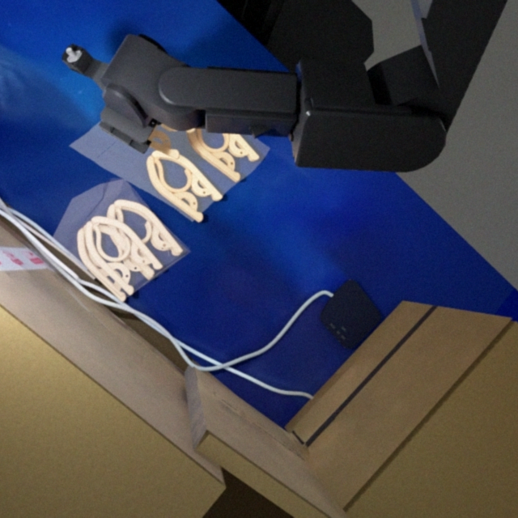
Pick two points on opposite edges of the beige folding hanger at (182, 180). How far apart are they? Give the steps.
Real size ≈ 6.7 cm
Edge pixels: (166, 196), (196, 167)
Size in pixels = √((196 - 166)² + (196 - 167)²) = 42 px
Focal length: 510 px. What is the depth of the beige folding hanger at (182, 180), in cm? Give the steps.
Distance from the camera = focal length × real size / size in pixels = 510 × 6.7 / 42 = 81.4 cm
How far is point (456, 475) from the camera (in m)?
0.604
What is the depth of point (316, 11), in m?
1.407
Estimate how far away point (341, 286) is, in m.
0.888
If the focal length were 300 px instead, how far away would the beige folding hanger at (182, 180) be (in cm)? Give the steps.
Distance from the camera = focal length × real size / size in pixels = 300 × 6.7 / 42 = 47.9 cm
